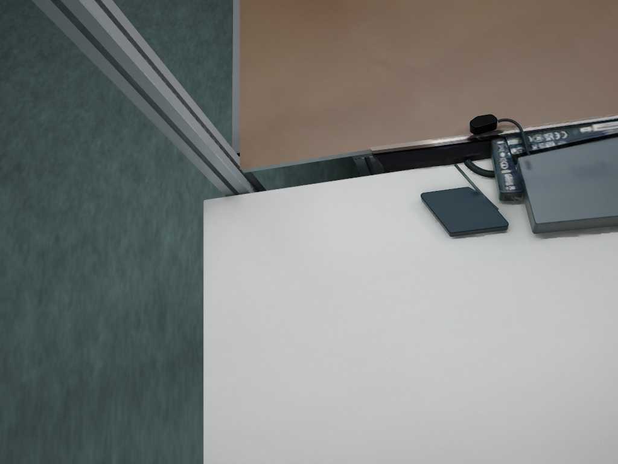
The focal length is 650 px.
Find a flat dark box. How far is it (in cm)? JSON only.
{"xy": [457, 204], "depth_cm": 86.5}
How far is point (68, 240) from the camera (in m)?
1.870
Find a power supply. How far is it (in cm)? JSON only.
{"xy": [512, 191], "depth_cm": 83.8}
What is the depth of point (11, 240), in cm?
191.8
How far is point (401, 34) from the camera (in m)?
0.953
